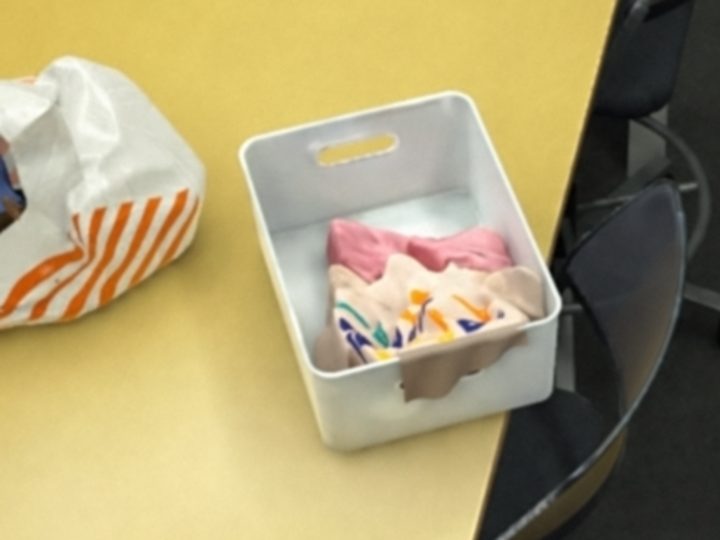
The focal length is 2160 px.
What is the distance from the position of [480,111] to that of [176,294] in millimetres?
486

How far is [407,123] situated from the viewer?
2.652 meters

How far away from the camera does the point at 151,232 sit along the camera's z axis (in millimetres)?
2625

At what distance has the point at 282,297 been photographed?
99.94 inches

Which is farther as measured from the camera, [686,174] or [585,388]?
[686,174]

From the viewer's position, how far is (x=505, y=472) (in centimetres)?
280.8

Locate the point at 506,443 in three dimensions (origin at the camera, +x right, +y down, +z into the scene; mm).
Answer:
(194, 229, 2839)

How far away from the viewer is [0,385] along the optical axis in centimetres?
259.9

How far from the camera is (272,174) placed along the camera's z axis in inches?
104.40

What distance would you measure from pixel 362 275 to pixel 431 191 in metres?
0.217

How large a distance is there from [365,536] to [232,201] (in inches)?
21.67

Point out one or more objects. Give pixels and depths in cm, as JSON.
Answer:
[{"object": "peach shirt", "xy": [458, 316], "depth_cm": 242.5}]

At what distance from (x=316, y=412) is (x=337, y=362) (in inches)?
2.59

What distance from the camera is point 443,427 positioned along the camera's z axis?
251.2 cm

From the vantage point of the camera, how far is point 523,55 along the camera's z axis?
2.911 metres

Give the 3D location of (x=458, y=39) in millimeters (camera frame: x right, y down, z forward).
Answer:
(134, -315, 2941)
